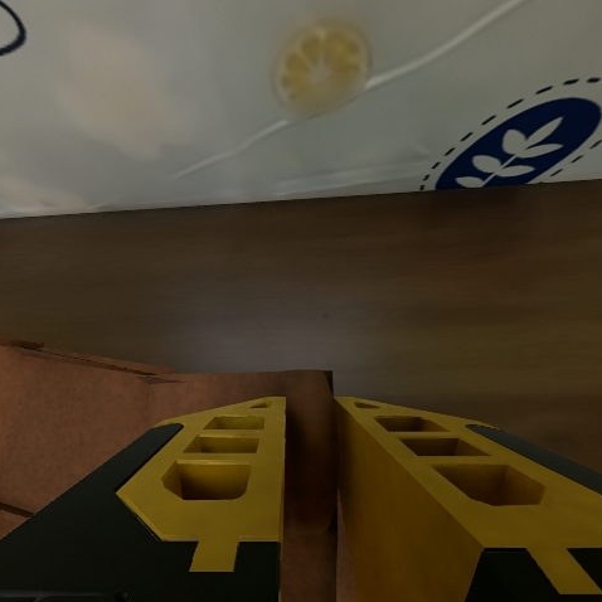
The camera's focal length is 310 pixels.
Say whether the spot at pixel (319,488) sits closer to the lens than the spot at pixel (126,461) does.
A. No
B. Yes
A
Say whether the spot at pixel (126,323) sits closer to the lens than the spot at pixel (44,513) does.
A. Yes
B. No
B
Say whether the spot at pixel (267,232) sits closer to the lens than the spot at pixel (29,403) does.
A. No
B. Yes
A
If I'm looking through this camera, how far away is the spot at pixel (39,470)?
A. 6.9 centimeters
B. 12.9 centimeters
B
